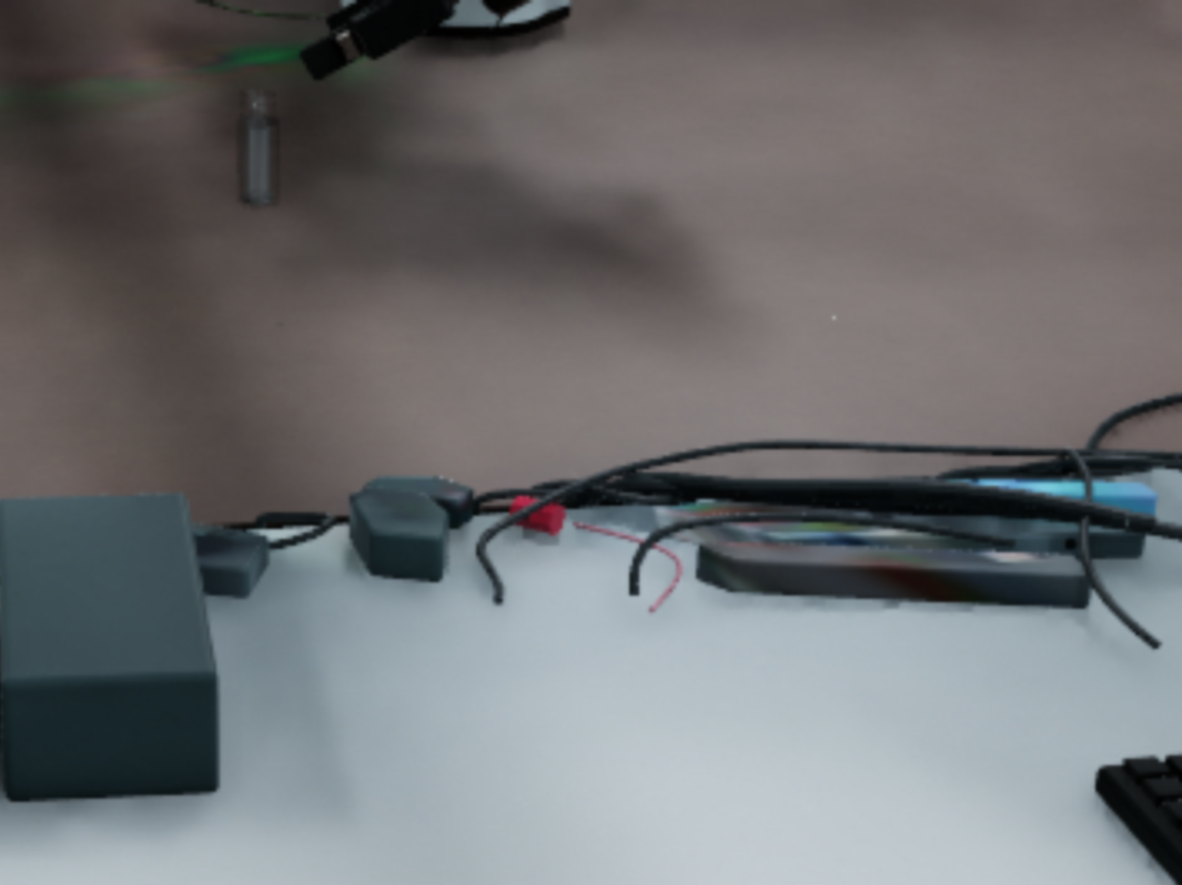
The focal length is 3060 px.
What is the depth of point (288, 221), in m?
1.986
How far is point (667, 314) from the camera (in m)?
1.831
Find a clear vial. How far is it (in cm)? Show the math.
Location: (264, 187)
Opposite edges: (258, 90), (258, 209)
Apparent size = 209 - 90 = 119 px
Physical size ≈ 7.8 cm
Distance from the camera = focal length × physical size / apparent size = 3060 × 7.8 / 119 = 200.6 cm
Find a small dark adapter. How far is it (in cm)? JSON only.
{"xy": [384, 530], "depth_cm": 146.0}
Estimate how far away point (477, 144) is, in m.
2.162
